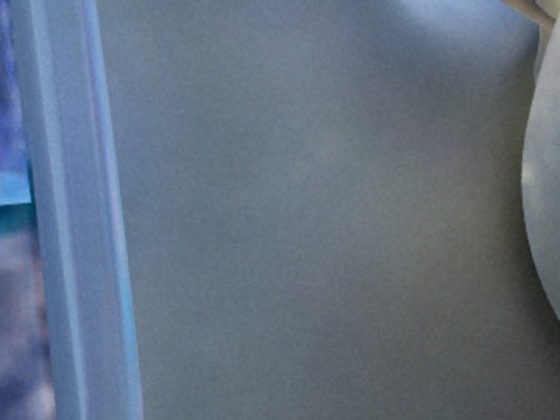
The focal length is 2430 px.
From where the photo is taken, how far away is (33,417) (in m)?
0.656

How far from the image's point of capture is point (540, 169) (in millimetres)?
595

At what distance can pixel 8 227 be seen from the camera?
0.666 m

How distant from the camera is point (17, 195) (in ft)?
2.185

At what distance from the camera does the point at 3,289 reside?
0.662m
